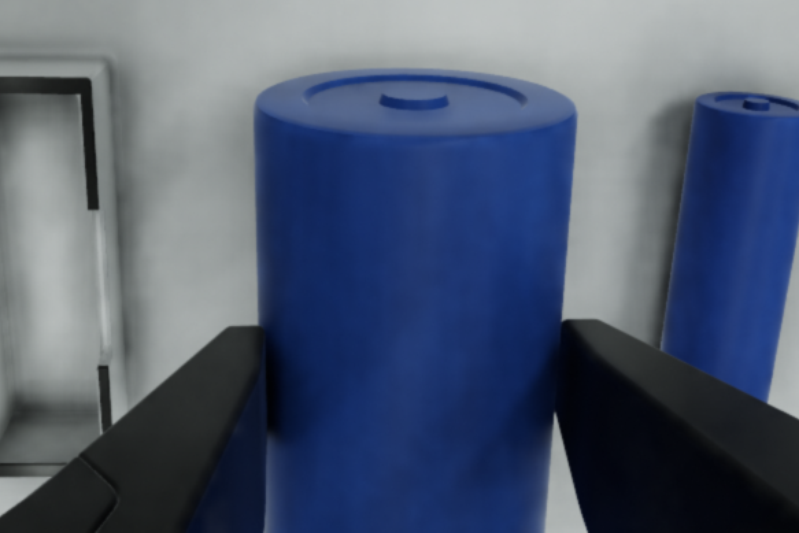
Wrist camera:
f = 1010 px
My fingers vs the thin blue cylinder at 740,144: how far apart, left to right? Answer in centimetres. Format: JSON Use signs: + is right.
=> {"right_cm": 4.5}
how far do the fingers have to go forward to get to the thin blue cylinder at 740,144
Answer in centimetres. Format: JSON
=> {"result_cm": 1.9}
vertical distance from gripper axis to the thin blue cylinder at 740,144 (end-effector frame)? Answer in centimetres. Format: JSON Use signs: + is up.
=> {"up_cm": 1.9}
